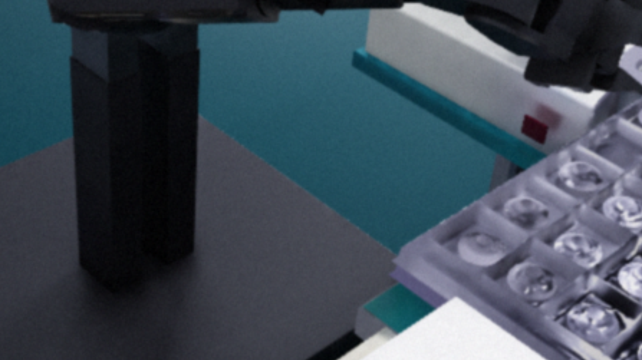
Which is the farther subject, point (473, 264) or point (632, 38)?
point (473, 264)

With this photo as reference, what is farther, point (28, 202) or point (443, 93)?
point (28, 202)

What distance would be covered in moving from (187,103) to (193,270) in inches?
10.72

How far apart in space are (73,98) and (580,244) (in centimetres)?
79.6

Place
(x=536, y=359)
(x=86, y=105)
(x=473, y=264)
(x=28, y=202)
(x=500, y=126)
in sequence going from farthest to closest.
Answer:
(x=28, y=202)
(x=86, y=105)
(x=500, y=126)
(x=473, y=264)
(x=536, y=359)

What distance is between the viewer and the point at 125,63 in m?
1.45

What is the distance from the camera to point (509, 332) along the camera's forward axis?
2.839ft

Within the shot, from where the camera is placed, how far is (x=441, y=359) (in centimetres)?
81.0

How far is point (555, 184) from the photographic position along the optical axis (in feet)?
3.32

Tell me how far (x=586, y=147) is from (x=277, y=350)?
0.67m

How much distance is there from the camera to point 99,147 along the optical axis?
1522mm

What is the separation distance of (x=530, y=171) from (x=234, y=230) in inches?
33.49

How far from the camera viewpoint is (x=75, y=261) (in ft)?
5.60

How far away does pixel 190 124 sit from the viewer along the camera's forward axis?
159.3cm

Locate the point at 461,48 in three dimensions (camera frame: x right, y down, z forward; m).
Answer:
(0.152, -0.142, 1.269)

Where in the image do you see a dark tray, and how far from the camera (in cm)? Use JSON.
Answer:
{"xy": [405, 281], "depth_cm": 93.0}

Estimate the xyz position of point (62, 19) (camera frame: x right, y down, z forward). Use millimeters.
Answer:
(-201, -125, 927)

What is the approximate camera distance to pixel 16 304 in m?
1.63
